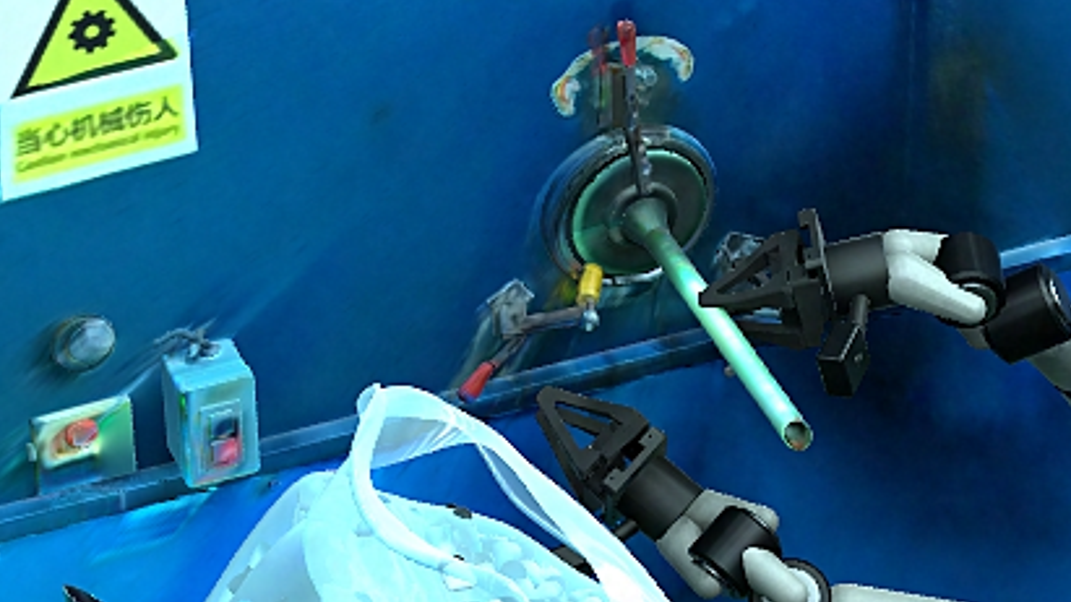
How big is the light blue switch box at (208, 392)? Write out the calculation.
True size ≈ 12.1 cm
Edges: (200, 328), (219, 482)
Size in the image = sqrt((219 - 200)^2 + (482 - 328)^2) = 155 px
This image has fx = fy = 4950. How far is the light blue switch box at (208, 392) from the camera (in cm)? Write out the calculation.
Distance = focal length * true size / size in the image = 4950 * 12.1 / 155 = 386.4 cm
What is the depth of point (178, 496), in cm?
386.7
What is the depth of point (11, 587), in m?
3.859
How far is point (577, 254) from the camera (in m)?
3.873
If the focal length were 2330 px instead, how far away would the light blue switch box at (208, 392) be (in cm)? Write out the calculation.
Distance = focal length * true size / size in the image = 2330 * 12.1 / 155 = 181.9 cm
